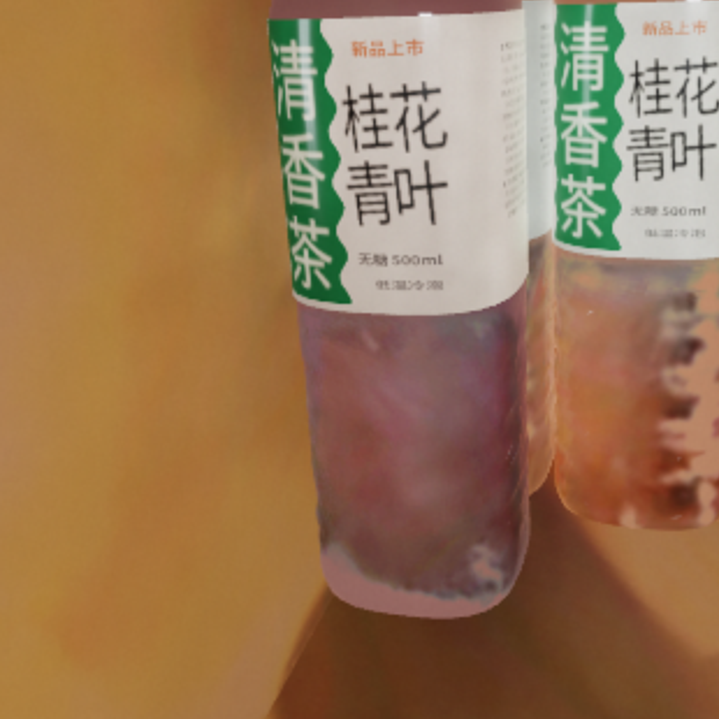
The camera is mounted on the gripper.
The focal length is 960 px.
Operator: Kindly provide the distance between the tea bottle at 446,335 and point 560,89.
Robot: 83 millimeters.
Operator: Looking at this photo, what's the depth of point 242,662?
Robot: 245 millimeters.
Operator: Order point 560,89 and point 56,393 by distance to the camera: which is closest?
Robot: Point 56,393.
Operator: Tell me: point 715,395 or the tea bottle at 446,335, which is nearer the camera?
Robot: The tea bottle at 446,335.
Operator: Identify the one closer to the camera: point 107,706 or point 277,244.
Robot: Point 107,706.
